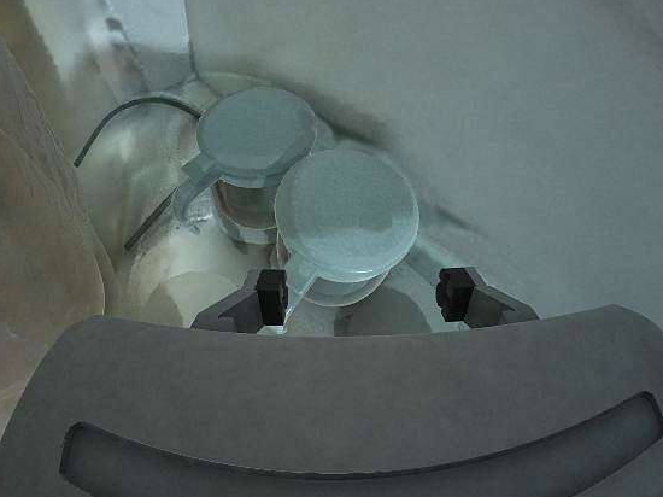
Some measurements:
For alignment with the dark cord seen at (175, 103), what lateral step should the arm take?
A: right 20cm B: left 20cm
B
Homework: in the wrist camera image, how far above or below the gripper axis is the dark cord seen at (175, 103)?
A: up 8cm B: down 8cm
A
Operator question: how far should I jog the arm left/right and up/down to center on pixel (305, 146)?
A: right 3cm, up 4cm B: left 3cm, down 4cm C: left 3cm, up 4cm D: right 3cm, down 4cm
C
What's the left-right separation from the fingertips to pixel (280, 95)?
A: right 5cm B: left 5cm
B
Where do I need to move, side to side and up and down, to be pointing at pixel (264, 123)?
A: right 6cm, down 6cm B: left 6cm, up 6cm C: right 6cm, up 6cm D: left 6cm, down 6cm
B
To reach the clear teal-lidded jar seen at (332, 231), how far do I go left or right, up or down, forward or back, in cm? A rough figure will do.
left 1cm, up 0cm, forward 4cm
How far ahead, along the approach direction, is the dark cord seen at (175, 103) from the gripper fingers?
A: 42cm B: 22cm C: 80cm D: 150cm
B
Robot self-check: advance 19cm in gripper direction; still short of pixel (305, 146)?
A: No B: Yes
A
